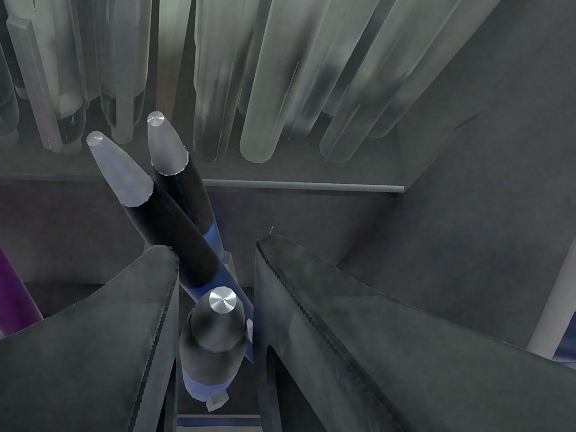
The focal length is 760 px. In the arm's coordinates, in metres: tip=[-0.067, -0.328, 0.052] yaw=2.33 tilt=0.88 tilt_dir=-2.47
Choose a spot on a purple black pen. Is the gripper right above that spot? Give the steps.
Purple black pen: pixel (5, 287)
Where the gripper would land: (154, 408)
Gap right in the picture ≈ -0.040 m
Gap up in the picture ≈ 0.017 m
Picture right, in the arm's axes = (cos(yaw), sin(yaw)) = (cos(2.33), sin(2.33)) = (-0.688, 0.725)
Picture up, in the arm's axes = (-sin(yaw), cos(yaw)) = (-0.725, -0.688)
Move = gap right · picture right + gap up · picture up = -0.040 · (-0.688, 0.725) + 0.017 · (-0.725, -0.688) = (0.015, -0.041) m
Goal = tip + move = (-0.067, -0.328) + (0.015, -0.041) = (-0.052, -0.369) m
Length of the move = √(0.015² + (-0.041)²) = 0.044 m
Lined up (within 0.02 m)? 0.044 ≥ 0.02, so no
